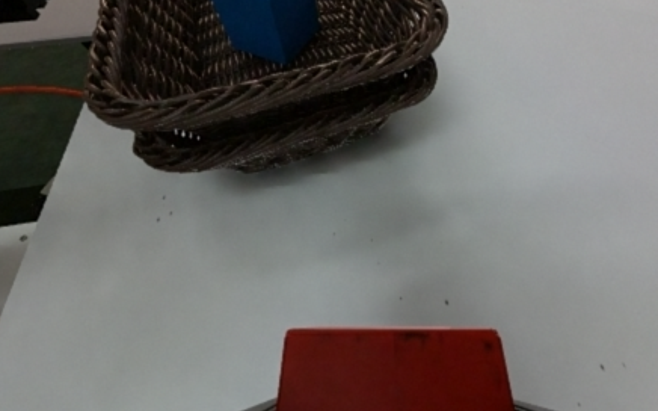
Input: Need depth of the blue cube seen at [279, 2] from the camera.
Output: 168 mm.
Input: Determine whether pixel [652, 117] or the dark brown wicker basket seen at [210, 157] is closer to the camera.
Output: The dark brown wicker basket seen at [210, 157].
Input: How far does the camera sit from pixel [513, 130]?
Output: 220 mm.
Input: Distance between the dark brown wicker basket seen at [210, 157] and the blue cube seen at [279, 2] please
Output: 106 mm.
Input: distance from camera to pixel [619, 139]?
Output: 206 mm.
Input: Range to pixel [129, 271]?
Output: 214 mm.
Input: How far does pixel [142, 253] lie from the point of view of this shot?
Output: 218 mm.
